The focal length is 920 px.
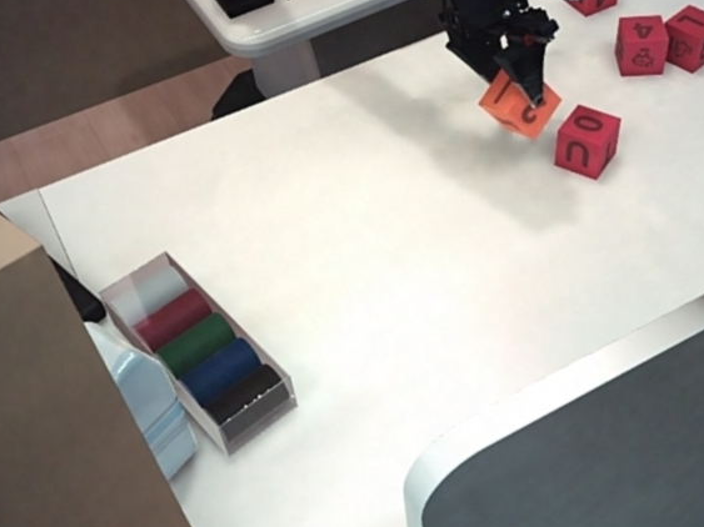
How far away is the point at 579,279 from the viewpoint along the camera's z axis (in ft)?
2.909

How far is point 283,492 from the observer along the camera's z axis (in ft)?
2.513

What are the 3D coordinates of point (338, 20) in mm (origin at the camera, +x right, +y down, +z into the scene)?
(-19, -334, 1270)

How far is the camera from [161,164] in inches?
41.72

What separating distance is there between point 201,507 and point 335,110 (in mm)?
517

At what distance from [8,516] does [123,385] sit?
188mm

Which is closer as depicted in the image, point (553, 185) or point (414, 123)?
point (553, 185)

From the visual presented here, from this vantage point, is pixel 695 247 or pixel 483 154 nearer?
pixel 695 247

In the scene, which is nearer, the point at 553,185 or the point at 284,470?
the point at 284,470

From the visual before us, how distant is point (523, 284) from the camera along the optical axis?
889 millimetres

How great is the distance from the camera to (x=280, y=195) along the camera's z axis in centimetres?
100.6

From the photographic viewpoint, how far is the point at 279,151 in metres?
1.055

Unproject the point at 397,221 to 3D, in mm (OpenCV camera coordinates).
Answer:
(47, -44, 963)

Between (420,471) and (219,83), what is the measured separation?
210.6 cm

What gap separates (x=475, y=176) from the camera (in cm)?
99.6

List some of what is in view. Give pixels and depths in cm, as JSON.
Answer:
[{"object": "orange letter block", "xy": [504, 105], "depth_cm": 90.7}, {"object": "red letter block", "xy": [637, 41], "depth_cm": 104.9}]

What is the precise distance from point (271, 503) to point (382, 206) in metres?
0.353

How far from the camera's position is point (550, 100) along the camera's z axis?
0.919 m
